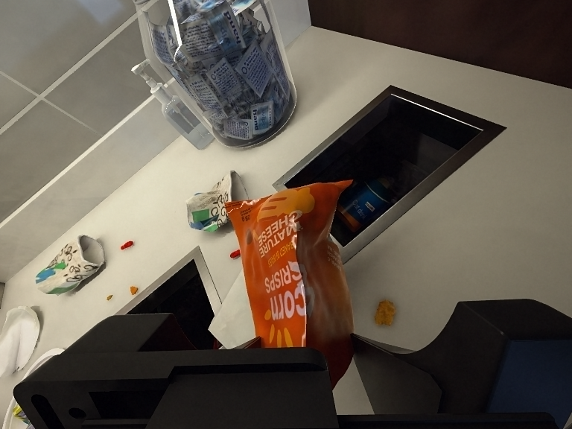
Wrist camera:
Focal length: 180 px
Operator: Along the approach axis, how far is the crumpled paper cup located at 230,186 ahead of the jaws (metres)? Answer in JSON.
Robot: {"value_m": 0.196}
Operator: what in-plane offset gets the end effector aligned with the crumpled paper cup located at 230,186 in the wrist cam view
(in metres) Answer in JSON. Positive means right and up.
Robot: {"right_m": -0.114, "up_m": 0.095}
